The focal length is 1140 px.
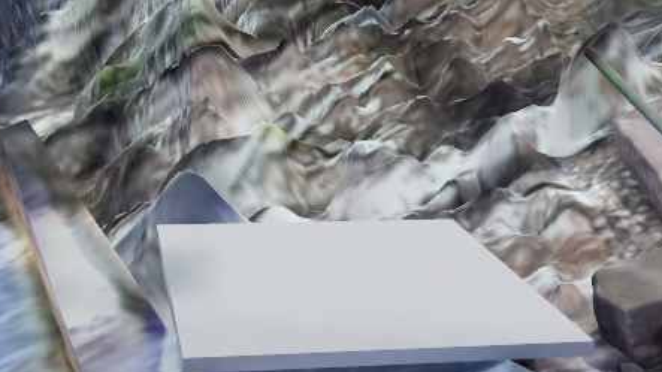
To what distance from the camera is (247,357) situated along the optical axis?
0.626 metres

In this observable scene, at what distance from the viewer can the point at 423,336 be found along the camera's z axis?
662mm

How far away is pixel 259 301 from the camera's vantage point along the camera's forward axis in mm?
713

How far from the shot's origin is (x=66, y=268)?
80.2 centimetres

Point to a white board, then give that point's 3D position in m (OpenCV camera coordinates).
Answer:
(401, 318), at (0.042, 0.079, 0.690)

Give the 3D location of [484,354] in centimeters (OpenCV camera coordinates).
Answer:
(8.7, 9.5, 65.4)

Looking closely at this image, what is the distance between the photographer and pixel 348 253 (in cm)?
82.0

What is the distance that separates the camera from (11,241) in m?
0.719

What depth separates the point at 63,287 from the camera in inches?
30.49

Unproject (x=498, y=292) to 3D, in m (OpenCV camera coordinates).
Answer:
(0.108, 0.068, 0.746)

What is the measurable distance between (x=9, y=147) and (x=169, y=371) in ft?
1.717

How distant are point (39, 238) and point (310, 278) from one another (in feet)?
0.763

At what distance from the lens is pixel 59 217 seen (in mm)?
892

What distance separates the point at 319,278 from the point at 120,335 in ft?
0.460
